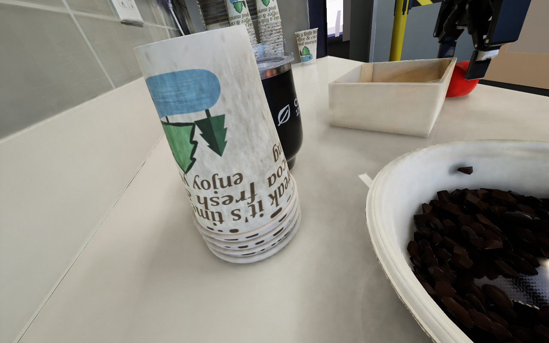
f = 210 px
Looking at this photo, is the cream open box at (387,107) or the upright paper cup at (306,42) farther from where the picture was taken? Tell me briefly.
Answer: The upright paper cup, by depth.
Please tell me the depth of pixel (307,279) as seen from the camera. Tell me briefly.
Answer: It's roughly 5.5 in from the lens.
From where this photo was taken, how far away is pixel (449,91)? Tell me briefly.
Answer: Looks like 13.0 in.
